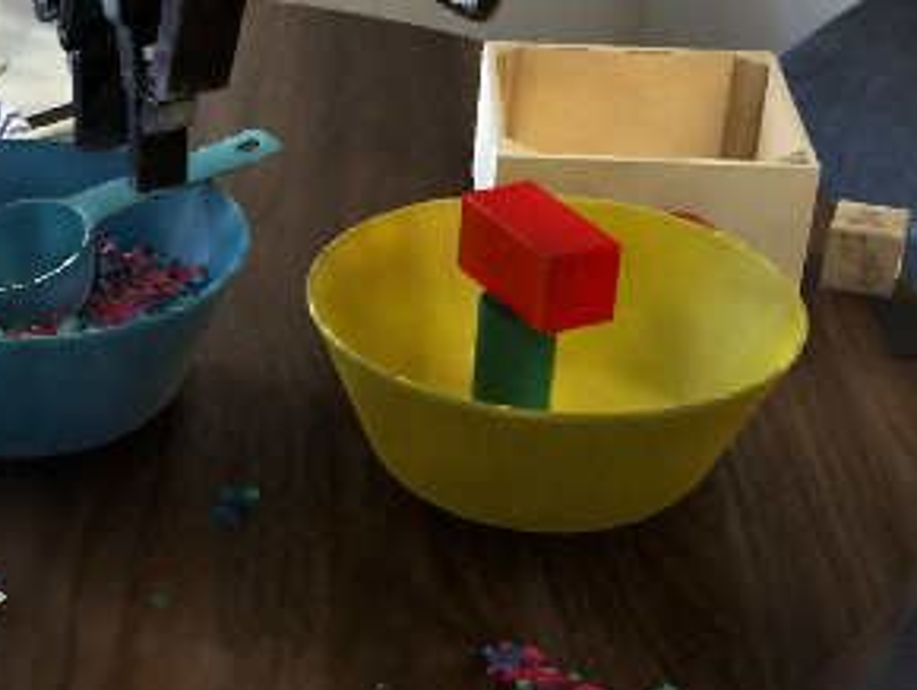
**Question:** what is distance of the red block at (567,280) to the camera
Roughly is fine.
**Answer:** It's 0.76 metres away.

**Question:** what is distance of the blue scoop to the camera
Roughly is fine.
**Answer:** It's 0.87 metres away.

**Question:** I need the width of the red block at (567,280). Roughly is fine.
**Answer:** About 0.04 metres.

**Question:** What is the length of the red block at (567,280) at its widest or tallest, whichever is longer? Roughly is fine.
**Answer:** It measures roughly 0.07 metres.

